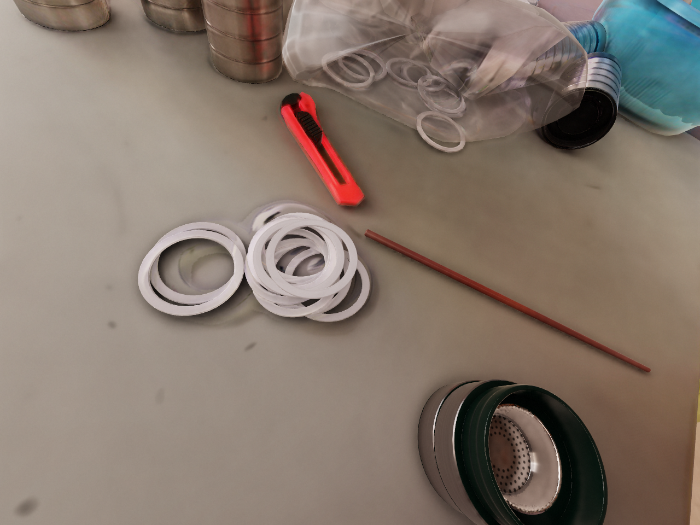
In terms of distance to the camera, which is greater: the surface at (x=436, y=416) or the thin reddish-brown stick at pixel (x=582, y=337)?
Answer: The thin reddish-brown stick at pixel (x=582, y=337)
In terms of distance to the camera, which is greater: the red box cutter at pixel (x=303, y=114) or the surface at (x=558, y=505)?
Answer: The red box cutter at pixel (x=303, y=114)
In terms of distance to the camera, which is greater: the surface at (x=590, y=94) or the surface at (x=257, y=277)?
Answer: The surface at (x=590, y=94)
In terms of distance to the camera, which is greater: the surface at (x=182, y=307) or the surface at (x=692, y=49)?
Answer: The surface at (x=692, y=49)
